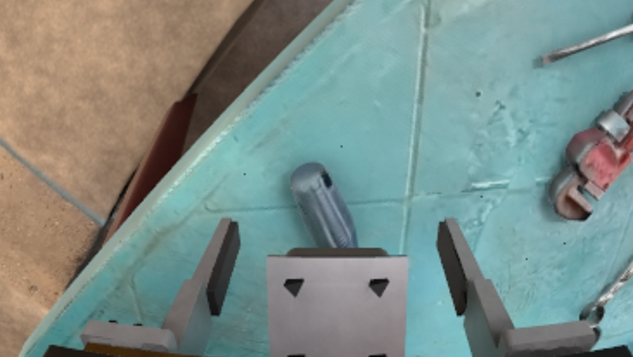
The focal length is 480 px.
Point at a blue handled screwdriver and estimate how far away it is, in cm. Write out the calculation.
Position in the image: (313, 182)
Endpoints: (302, 219), (343, 198)
Size in pixels = sqrt((343 - 302)^2 + (219 - 198)^2) = 46 px
True size: about 2.5 cm
Distance from the camera = focal length * true size / size in pixels = 480 * 2.5 / 46 = 26.1 cm
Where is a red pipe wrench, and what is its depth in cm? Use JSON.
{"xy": [609, 144], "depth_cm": 26.8}
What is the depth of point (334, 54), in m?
0.245
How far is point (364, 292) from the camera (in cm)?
8.8
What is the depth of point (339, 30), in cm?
24.0
